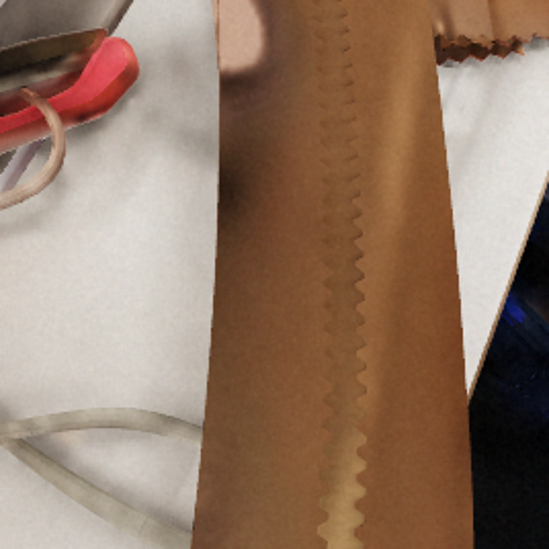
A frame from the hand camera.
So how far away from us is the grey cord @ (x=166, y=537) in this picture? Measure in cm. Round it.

~13 cm.

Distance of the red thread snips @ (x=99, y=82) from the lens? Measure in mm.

~163 mm.

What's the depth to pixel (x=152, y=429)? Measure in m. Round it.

~0.14 m.

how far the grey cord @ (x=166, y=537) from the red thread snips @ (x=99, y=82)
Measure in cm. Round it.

~10 cm.

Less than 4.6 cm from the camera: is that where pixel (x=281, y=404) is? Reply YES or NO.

NO.

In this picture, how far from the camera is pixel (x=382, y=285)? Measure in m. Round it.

~0.09 m.

